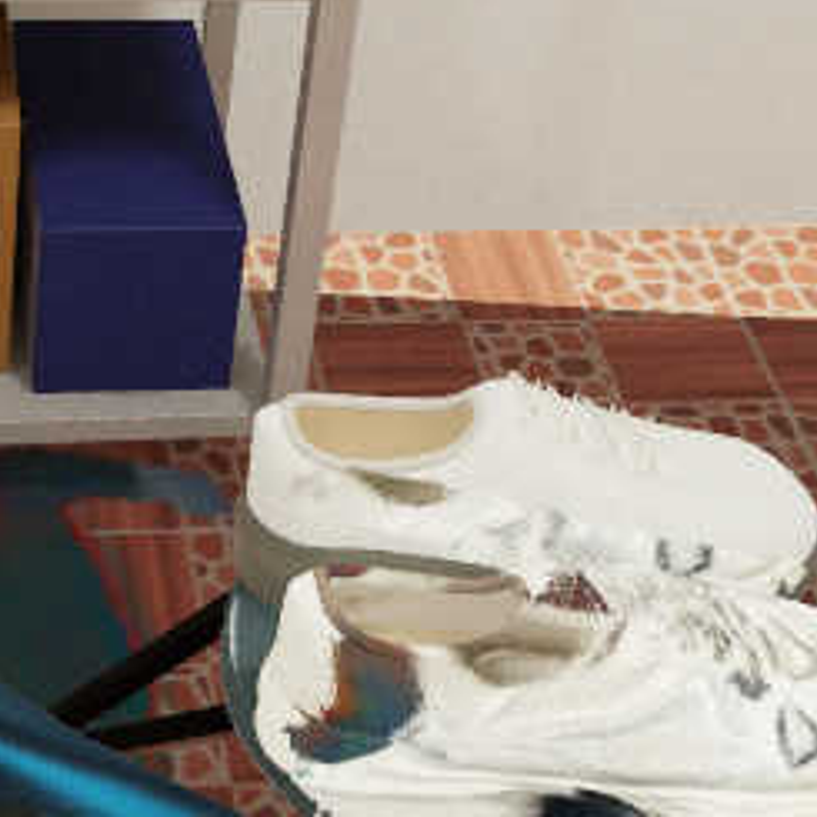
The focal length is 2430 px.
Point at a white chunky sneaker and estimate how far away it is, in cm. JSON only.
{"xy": [611, 685], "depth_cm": 117.8}
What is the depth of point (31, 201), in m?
1.986
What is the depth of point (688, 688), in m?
1.185
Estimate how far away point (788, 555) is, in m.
1.323
